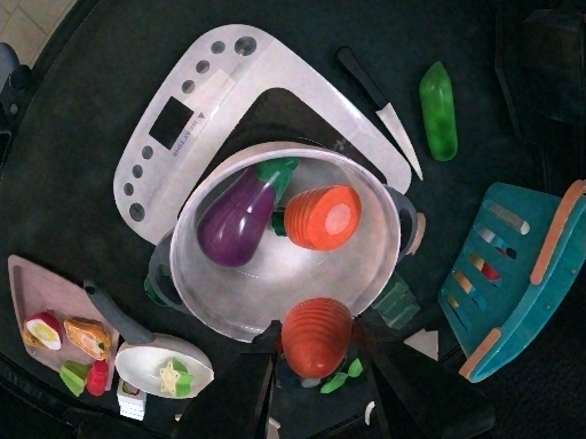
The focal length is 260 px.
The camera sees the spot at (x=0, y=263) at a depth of 6.3 inches.
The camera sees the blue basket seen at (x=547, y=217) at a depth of 6.3 inches.
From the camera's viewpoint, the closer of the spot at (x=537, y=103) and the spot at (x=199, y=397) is the spot at (x=199, y=397).
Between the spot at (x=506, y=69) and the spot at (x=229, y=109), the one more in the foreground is the spot at (x=229, y=109).
